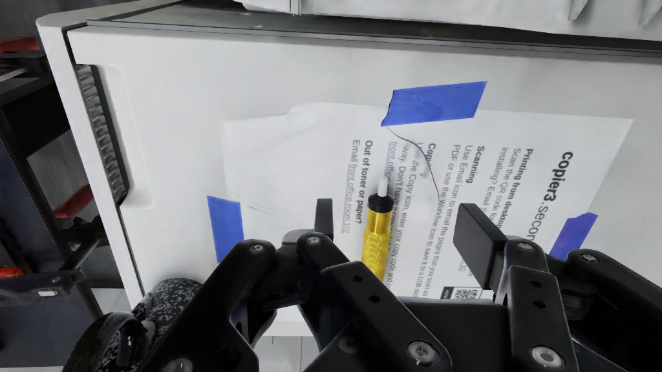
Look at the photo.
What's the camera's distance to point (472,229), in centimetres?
14.9 centimetres from the camera.
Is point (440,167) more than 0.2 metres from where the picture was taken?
Yes.
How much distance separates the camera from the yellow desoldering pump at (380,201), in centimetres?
The yellow desoldering pump at (380,201) sits about 25.2 centimetres away.
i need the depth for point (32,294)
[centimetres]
It's roughly 36.9 centimetres from the lens.
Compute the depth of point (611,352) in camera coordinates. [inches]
Looks like 4.2 inches.
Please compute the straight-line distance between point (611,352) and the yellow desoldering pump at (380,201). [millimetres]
Estimated: 158 millimetres.
